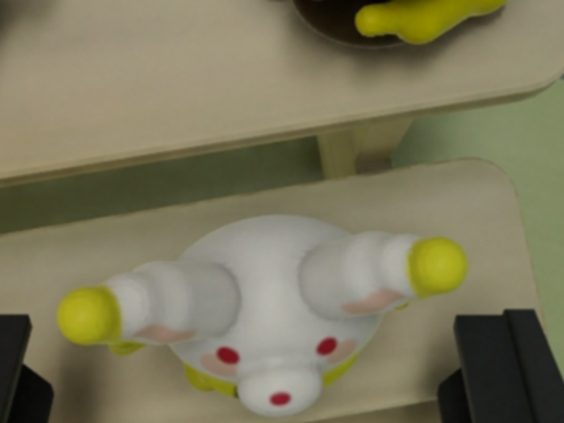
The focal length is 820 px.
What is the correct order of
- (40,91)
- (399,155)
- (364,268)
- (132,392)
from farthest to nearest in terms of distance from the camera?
(399,155)
(132,392)
(40,91)
(364,268)

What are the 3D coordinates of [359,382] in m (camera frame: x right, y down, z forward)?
(0.017, 0.037, 0.178)

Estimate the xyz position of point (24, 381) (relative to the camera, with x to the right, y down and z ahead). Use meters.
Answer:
(-0.042, 0.028, 0.132)

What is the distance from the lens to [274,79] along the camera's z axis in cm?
13.5

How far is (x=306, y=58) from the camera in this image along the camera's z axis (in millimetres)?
136

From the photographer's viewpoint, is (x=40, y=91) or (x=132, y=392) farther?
(x=132, y=392)

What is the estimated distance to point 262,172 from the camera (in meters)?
0.284

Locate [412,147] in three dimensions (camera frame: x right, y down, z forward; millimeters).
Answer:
(45, -22, 286)

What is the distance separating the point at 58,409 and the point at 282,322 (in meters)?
0.074

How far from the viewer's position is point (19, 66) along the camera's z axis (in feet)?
0.445

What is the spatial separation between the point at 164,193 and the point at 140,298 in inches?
6.96

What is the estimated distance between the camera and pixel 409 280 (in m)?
0.110

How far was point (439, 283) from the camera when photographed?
106mm

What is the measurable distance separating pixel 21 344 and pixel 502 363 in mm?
71

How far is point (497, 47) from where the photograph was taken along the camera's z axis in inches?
5.36

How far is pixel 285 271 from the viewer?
0.129 metres

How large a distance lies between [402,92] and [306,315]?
40mm

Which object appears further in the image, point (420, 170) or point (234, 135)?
point (420, 170)

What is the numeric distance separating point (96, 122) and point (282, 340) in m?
0.047

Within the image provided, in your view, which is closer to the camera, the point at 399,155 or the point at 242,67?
the point at 242,67

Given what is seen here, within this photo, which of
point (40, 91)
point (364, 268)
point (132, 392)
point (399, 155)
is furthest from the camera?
point (399, 155)

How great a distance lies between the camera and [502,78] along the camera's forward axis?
13.5 cm

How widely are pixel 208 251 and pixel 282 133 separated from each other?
2.3 centimetres
